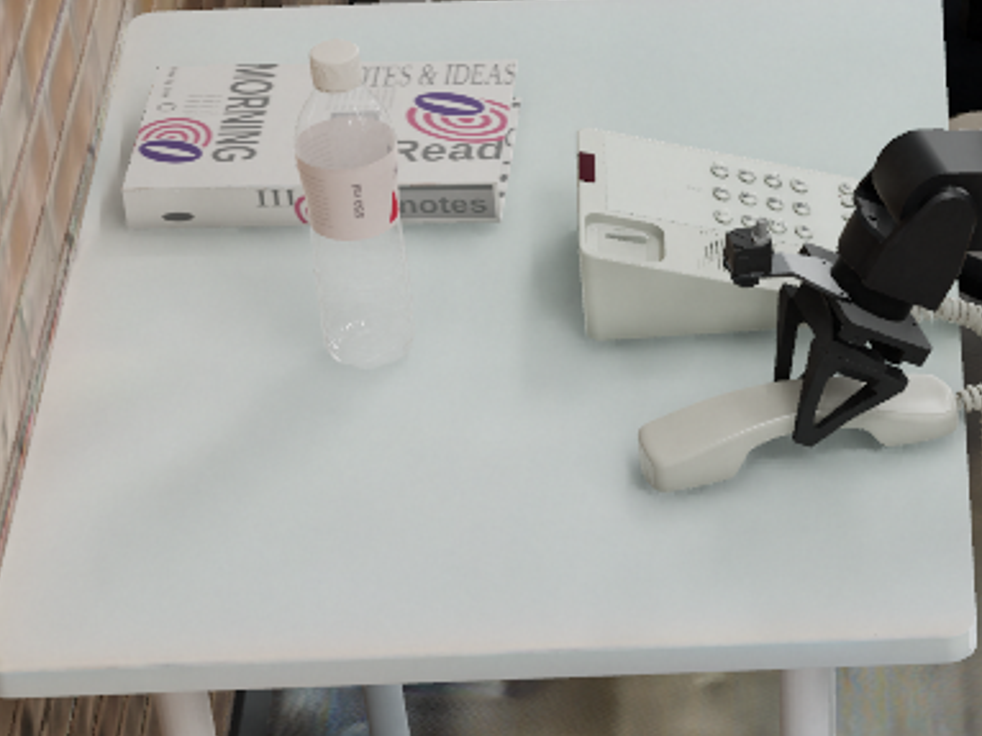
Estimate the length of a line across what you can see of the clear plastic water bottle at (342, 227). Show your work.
True size ≈ 5.8 cm
Edges: (310, 231), (399, 222)
Apparent size = sqrt((399 - 310)^2 + (231 - 222)^2) = 89 px
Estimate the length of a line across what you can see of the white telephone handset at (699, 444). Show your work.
True size ≈ 10.4 cm
Edges: (641, 464), (797, 412)
Apparent size = sqrt((797 - 641)^2 + (464 - 412)^2) = 164 px
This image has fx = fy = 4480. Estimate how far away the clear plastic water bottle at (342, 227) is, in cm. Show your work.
Depth = focal length * true size / apparent size = 4480 * 5.8 / 89 = 292.0 cm
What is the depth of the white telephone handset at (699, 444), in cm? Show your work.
Depth = focal length * true size / apparent size = 4480 * 10.4 / 164 = 284.1 cm
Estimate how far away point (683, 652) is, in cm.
271.4
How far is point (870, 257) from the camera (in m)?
2.783
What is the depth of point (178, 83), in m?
3.212
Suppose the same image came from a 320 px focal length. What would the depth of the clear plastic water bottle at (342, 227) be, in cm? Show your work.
Depth = focal length * true size / apparent size = 320 * 5.8 / 89 = 20.9 cm
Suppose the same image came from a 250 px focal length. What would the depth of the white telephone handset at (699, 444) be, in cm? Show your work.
Depth = focal length * true size / apparent size = 250 * 10.4 / 164 = 15.9 cm
